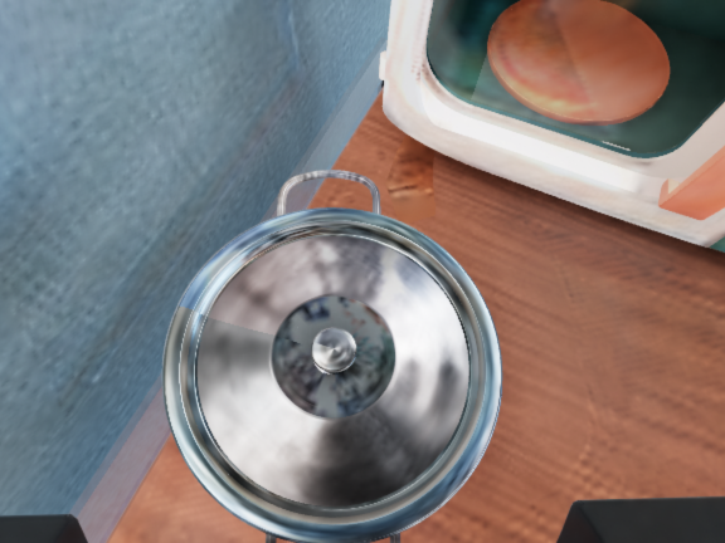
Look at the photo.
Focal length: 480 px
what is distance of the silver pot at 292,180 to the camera Maybe 171 mm.
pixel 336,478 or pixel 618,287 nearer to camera Pixel 336,478 sits closer.
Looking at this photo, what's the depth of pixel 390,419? Pixel 390,419 sits about 137 mm away.
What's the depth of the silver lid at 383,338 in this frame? I'd estimate 144 mm.
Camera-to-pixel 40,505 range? About 261 mm.
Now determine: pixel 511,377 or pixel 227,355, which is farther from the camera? Pixel 511,377, I'd say.
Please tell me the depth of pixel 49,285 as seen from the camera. Maybe 212 mm.
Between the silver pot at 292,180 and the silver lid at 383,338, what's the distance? My estimate is 66 mm.
